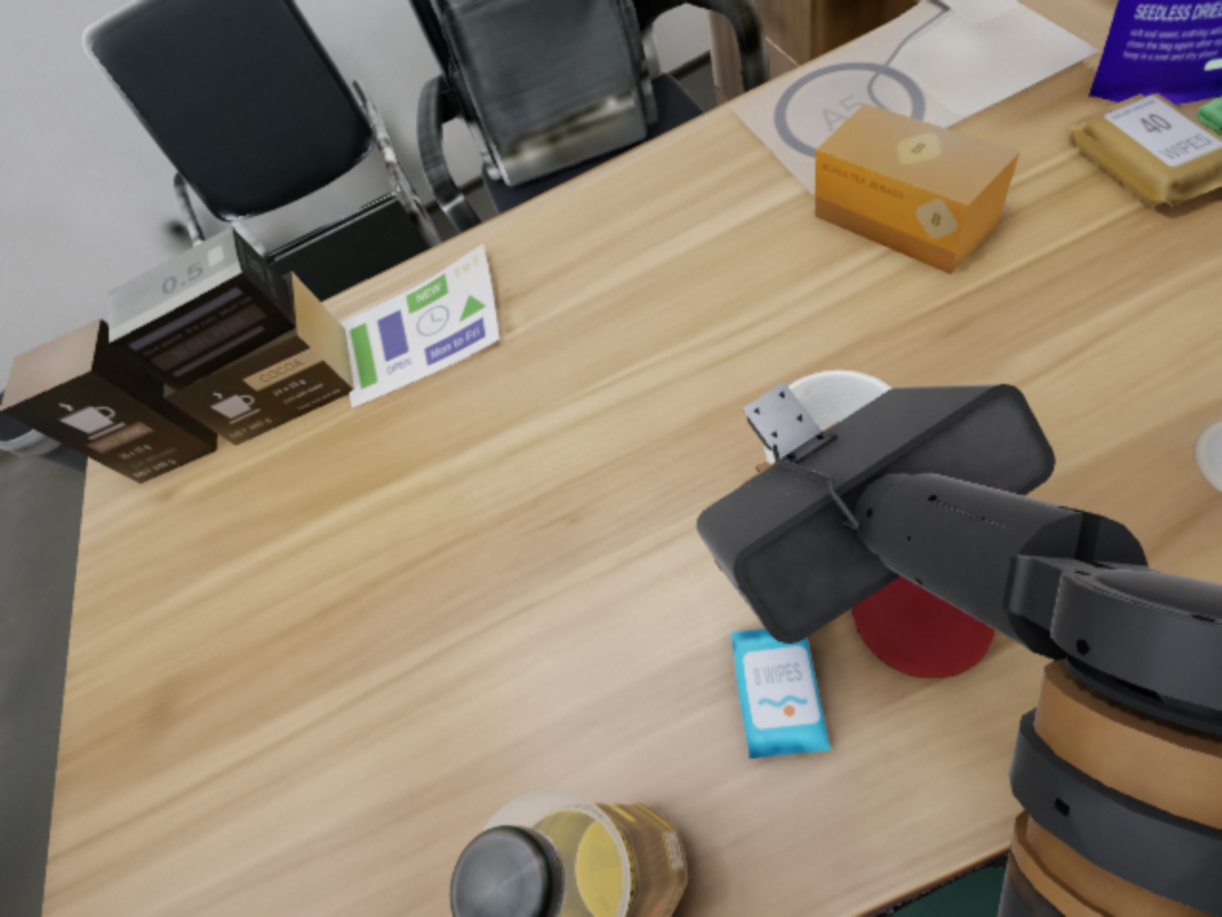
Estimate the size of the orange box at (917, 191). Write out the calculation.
Actual size ≈ 17.1 cm
Edges: (815, 159), (1000, 217)
Size in the image = √((1000 − 815)² + (217 − 159)²) = 194 px
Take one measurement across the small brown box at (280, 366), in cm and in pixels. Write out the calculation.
Actual size ≈ 17.5 cm
Edges: (213, 429), (334, 317)
Size in the image = √((334 − 213)² + (429 − 317)²) = 165 px
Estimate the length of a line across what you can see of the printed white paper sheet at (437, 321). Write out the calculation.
Actual size ≈ 18.1 cm
Edges: (351, 369), (492, 291)
Size in the image = √((492 − 351)² + (369 − 291)²) = 161 px
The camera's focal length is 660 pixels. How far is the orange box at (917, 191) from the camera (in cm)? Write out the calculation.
Distance from the camera = focal length × actual size / size in the image = 660 × 17.1 / 194 = 58.2 cm
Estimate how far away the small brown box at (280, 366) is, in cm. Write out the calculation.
Distance from the camera = focal length × actual size / size in the image = 660 × 17.5 / 165 = 70.0 cm
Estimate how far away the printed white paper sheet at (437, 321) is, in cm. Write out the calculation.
Distance from the camera = focal length × actual size / size in the image = 660 × 18.1 / 161 = 74.2 cm
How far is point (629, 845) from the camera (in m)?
0.320
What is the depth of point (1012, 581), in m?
0.178
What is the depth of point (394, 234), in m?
1.544
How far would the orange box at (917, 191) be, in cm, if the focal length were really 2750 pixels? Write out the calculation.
Distance from the camera = focal length × actual size / size in the image = 2750 × 17.1 / 194 = 242.4 cm
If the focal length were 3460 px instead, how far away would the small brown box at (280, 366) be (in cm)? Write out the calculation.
Distance from the camera = focal length × actual size / size in the image = 3460 × 17.5 / 165 = 367.0 cm
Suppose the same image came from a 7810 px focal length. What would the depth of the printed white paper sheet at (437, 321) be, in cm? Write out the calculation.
Distance from the camera = focal length × actual size / size in the image = 7810 × 18.1 / 161 = 878.0 cm
